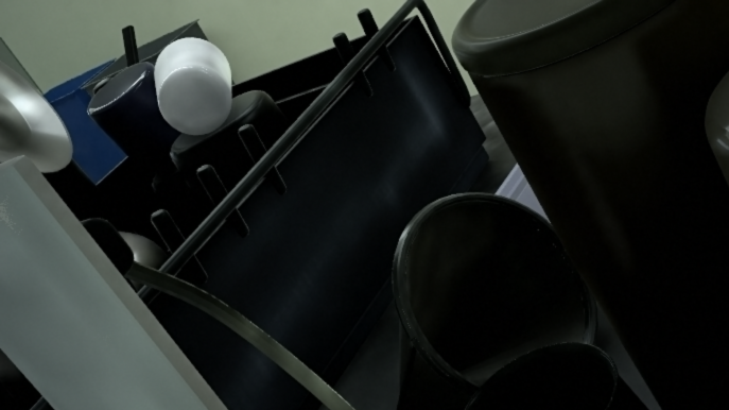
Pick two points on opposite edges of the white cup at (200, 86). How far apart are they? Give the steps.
Physical size ~ 5.3 cm
Edges: (154, 86), (231, 86)
Size in pixels = 231 - 154 = 77 px
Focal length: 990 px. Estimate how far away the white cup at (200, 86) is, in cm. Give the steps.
Distance = focal length * physical size / size in pixels = 990 * 5.3 / 77 = 68.1 cm
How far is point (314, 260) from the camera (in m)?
0.618
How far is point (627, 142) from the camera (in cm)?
32.0
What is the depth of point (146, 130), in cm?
77.4
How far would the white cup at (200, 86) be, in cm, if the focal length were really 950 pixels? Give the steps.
Distance = focal length * physical size / size in pixels = 950 * 5.3 / 77 = 65.4 cm
